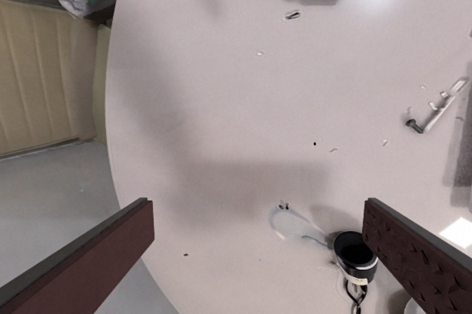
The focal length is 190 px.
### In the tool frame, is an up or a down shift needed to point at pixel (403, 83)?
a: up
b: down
a

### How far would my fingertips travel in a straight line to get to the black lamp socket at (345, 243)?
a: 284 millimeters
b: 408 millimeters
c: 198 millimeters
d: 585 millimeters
c

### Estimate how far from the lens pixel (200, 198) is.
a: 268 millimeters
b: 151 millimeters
a

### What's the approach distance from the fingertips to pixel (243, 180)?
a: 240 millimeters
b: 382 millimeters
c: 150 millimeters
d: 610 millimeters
c

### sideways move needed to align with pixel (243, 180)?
Left: 17 millimeters

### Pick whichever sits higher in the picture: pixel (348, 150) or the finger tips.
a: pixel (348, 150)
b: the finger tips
a

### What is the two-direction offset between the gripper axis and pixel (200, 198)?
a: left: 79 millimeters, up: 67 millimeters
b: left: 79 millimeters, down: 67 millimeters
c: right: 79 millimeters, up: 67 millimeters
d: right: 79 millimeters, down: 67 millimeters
b

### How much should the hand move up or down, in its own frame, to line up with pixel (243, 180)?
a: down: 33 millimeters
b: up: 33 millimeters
a

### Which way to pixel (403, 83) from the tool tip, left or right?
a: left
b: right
b

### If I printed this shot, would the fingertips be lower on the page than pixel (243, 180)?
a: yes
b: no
a

